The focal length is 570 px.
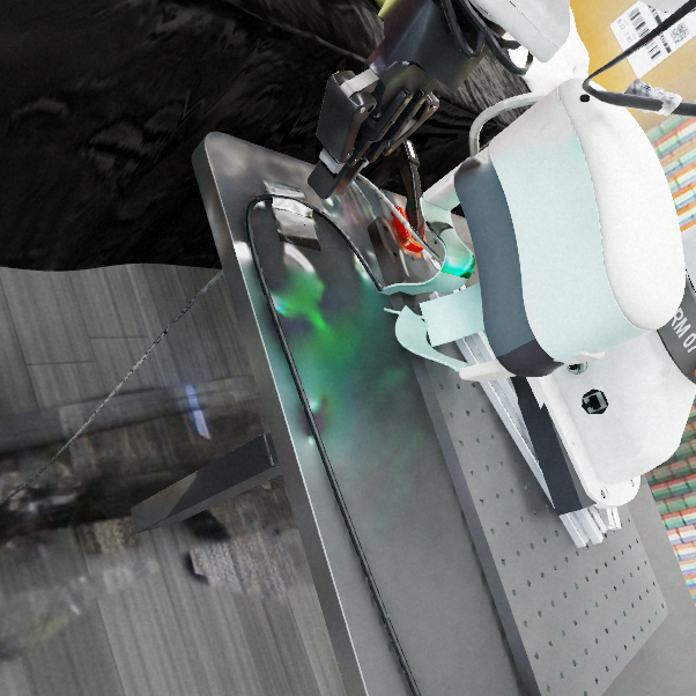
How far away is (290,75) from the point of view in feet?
1.521

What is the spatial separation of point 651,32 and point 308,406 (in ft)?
0.865

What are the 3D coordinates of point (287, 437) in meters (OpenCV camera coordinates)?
(-0.038, 0.060, 0.368)

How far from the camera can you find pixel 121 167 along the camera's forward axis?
18.73 inches

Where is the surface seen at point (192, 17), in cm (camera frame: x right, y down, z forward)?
(-9.1, -19.4, 38.5)

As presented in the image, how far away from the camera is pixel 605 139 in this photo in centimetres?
32.5

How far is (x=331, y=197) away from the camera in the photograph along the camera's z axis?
1.680ft

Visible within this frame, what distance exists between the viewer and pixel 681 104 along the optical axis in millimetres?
315

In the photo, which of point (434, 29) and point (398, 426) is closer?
point (434, 29)

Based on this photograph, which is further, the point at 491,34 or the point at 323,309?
the point at 323,309

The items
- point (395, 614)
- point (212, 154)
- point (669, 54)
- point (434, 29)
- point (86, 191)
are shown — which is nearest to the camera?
point (395, 614)

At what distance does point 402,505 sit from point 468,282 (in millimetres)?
276

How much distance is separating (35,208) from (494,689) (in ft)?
1.664

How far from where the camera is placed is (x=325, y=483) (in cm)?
36.8

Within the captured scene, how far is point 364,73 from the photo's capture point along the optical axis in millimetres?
404

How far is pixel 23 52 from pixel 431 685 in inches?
17.87

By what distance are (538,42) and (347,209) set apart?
0.711 ft

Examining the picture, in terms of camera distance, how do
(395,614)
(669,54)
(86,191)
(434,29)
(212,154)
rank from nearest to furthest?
(395,614) → (434,29) → (212,154) → (86,191) → (669,54)

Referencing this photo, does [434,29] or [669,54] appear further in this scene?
[669,54]

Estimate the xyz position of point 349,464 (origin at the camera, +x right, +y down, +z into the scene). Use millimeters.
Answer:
(3, 82, 390)

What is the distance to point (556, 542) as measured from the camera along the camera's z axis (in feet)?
1.637

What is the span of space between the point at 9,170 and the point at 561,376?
17.88 inches

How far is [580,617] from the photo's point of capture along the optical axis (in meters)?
0.473
